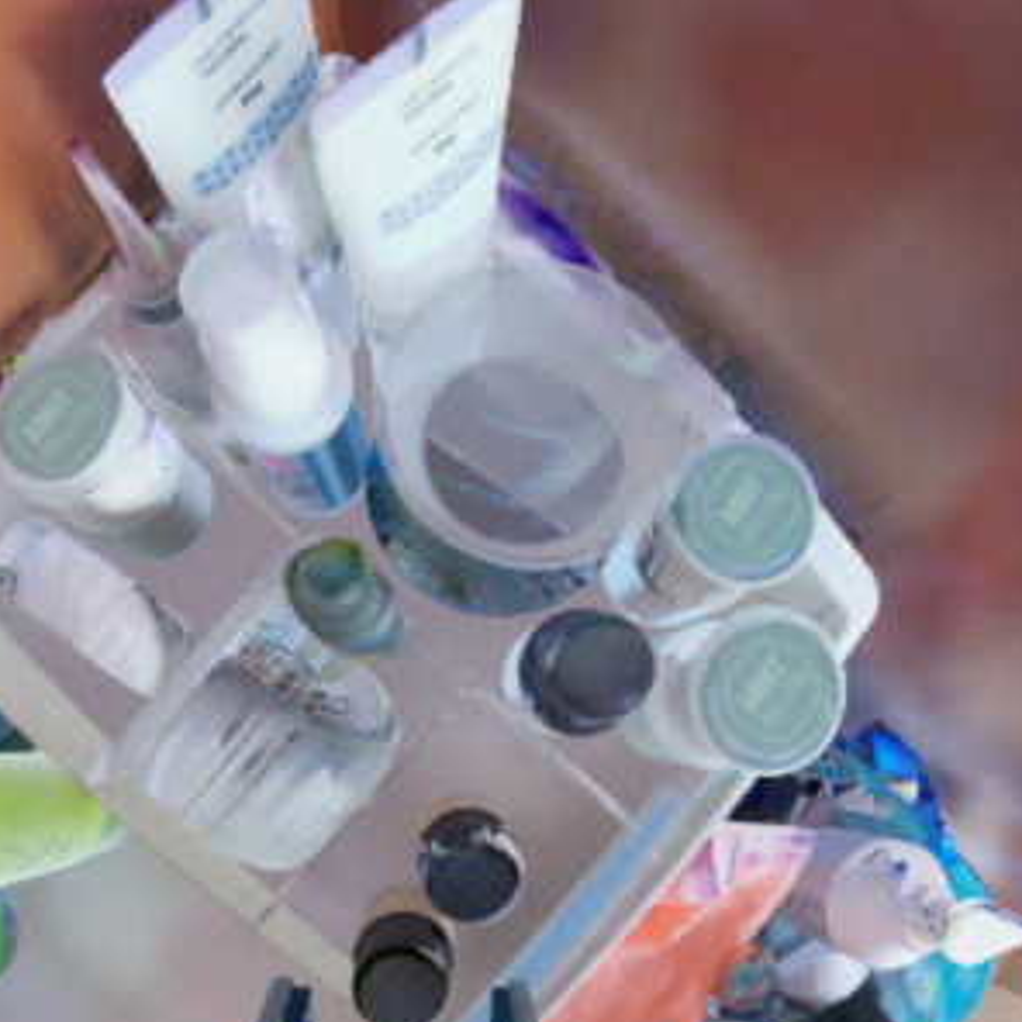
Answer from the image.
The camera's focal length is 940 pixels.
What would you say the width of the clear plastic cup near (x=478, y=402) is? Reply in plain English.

I'd estimate 61 millimetres.

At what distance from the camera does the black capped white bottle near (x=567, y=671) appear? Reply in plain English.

172 millimetres or so.

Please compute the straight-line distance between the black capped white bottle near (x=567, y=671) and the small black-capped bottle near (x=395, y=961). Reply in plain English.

Roughly 69 millimetres in a straight line.

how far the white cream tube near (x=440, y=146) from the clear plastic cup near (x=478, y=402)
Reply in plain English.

Around 48 millimetres.

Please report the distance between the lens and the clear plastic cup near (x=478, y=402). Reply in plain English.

Estimated at 172 millimetres.

